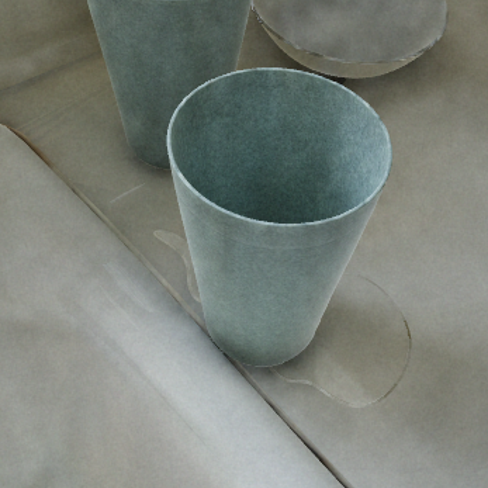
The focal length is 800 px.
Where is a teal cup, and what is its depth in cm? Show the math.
Position in the image: (239, 144)
Endpoints: (202, 310), (315, 74)
Size in the image = √((315 - 202)² + (310 - 74)²) = 262 px
Physical size ≈ 11.8 cm
Depth = focal length × physical size / size in the image = 800 × 11.8 / 262 = 36.0 cm
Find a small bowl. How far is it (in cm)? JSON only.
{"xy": [384, 7], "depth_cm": 58.3}
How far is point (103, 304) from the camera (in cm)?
38.9
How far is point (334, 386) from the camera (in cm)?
39.5
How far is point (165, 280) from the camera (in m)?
0.423
